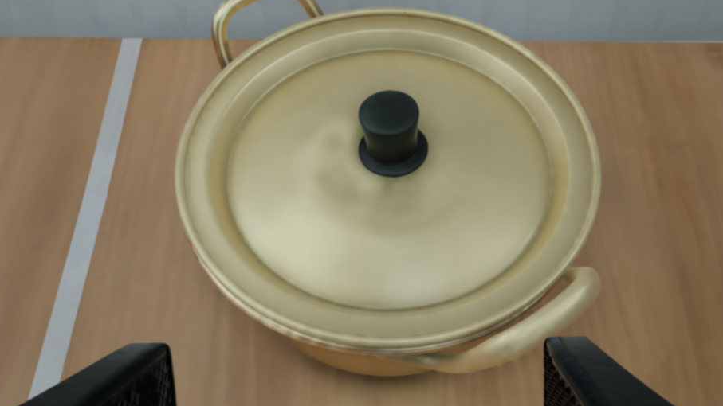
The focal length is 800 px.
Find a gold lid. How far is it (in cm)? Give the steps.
Location: (417, 117)
Endpoints: (174, 177), (600, 177)
Apparent span = 600 - 174 = 426 px
Actual span ≈ 16.8 cm
Depth = focal length × actual span / apparent span = 800 × 16.8 / 426 = 31.5 cm
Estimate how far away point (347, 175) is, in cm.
31.2
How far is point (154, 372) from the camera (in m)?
0.11
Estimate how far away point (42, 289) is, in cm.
37.0
